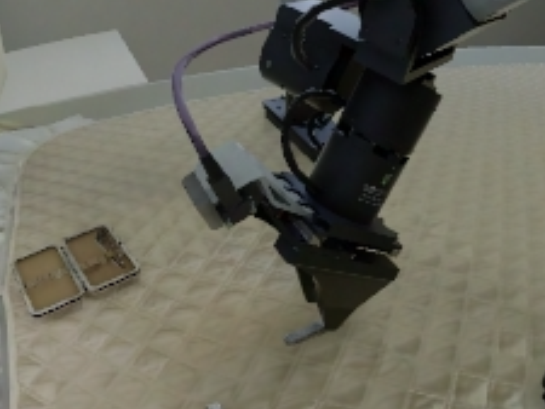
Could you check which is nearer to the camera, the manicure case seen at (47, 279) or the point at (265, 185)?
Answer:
point at (265, 185)
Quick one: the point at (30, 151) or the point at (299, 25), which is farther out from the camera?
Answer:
point at (30, 151)
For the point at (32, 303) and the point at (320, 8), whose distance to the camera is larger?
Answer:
point at (32, 303)
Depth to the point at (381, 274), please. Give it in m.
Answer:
0.355
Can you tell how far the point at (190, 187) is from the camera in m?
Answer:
0.323
